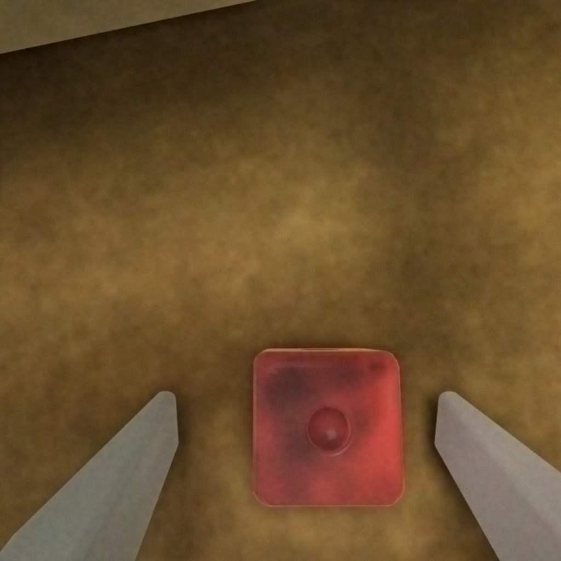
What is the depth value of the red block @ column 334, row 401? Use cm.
8.9 centimeters

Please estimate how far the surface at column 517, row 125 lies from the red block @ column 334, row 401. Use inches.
4.4 inches

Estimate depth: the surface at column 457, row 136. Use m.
0.133 meters

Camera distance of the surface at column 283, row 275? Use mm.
127 millimeters

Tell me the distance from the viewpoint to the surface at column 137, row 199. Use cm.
13.0 centimeters

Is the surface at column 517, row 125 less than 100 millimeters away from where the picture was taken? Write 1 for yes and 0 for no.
0

